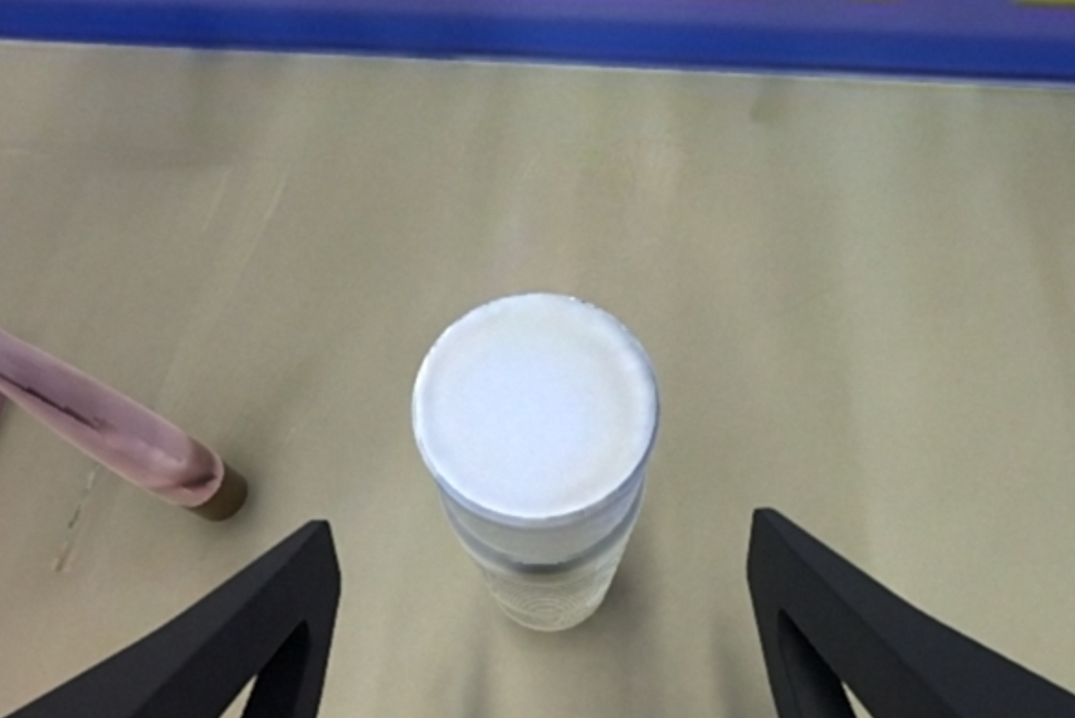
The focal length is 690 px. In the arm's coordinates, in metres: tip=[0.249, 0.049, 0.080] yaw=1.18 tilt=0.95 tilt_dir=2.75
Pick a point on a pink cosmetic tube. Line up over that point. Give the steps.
Pink cosmetic tube: pixel (101, 430)
Going straight down, the gripper lands at: (541, 550)
Gap right in the picture ≈ -0.102 m
Gap up in the picture ≈ 0.034 m
Picture right, in the arm's axes = (cos(yaw), sin(yaw)) = (cos(1.18), sin(1.18)) = (0.381, 0.925)
Picture up, in the arm's axes = (-sin(yaw), cos(yaw)) = (-0.925, 0.381)
Move = gap right × picture right + gap up × picture up = -0.102 × (0.381, 0.925) + 0.034 × (-0.925, 0.381) = (-0.070, -0.081) m
New position = tip + move = (0.249, 0.049) + (-0.070, -0.081) = (0.179, -0.032) m
Length of the move = √((-0.070)² + (-0.081)²) = 0.107 m
Already lined up (within 0.02 m)? 0.107 ≥ 0.02, so no
